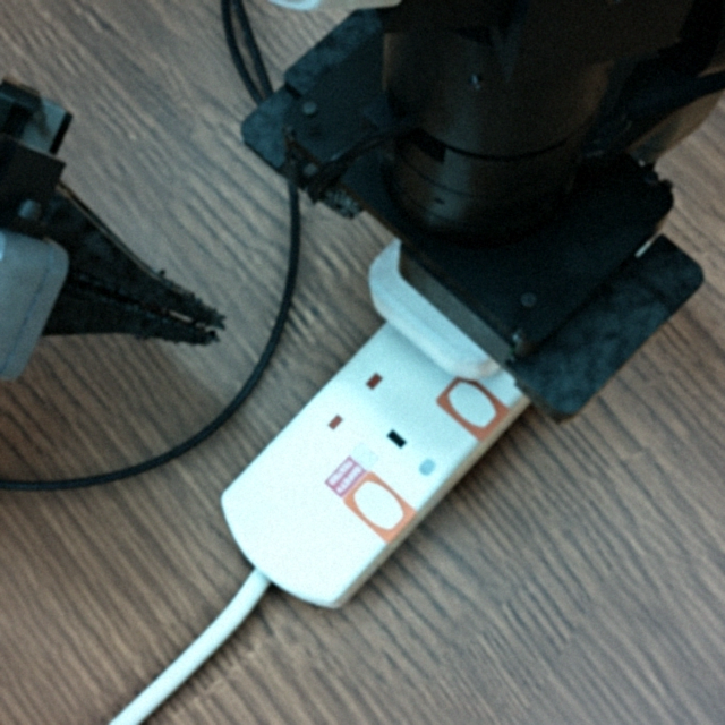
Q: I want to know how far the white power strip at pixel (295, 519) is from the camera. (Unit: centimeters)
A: 51.5
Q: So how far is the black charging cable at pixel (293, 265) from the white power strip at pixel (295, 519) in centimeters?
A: 11.4
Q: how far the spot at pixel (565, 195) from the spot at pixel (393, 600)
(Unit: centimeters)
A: 21.4
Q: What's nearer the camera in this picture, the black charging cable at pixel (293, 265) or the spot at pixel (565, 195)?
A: spot at pixel (565, 195)
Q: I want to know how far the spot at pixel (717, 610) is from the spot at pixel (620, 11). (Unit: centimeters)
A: 32.8
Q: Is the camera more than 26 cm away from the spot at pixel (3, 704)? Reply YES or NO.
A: YES.
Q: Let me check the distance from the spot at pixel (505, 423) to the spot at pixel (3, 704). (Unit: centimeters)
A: 22.9
